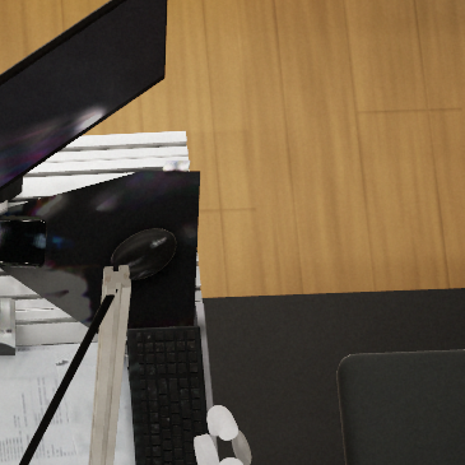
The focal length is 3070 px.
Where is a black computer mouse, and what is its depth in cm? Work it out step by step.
Location: (142, 261)
Edge pixels: (134, 234), (154, 273)
Span in the image = sqrt((154 - 134)^2 + (273 - 234)^2) = 44 px
True span ≈ 6.5 cm
Distance from the camera = focal length * true span / span in the image = 3070 * 6.5 / 44 = 453.5 cm
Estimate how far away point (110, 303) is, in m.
3.512
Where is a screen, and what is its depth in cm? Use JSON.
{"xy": [80, 64], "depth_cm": 425.9}
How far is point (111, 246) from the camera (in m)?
4.514
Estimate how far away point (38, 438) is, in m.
3.433
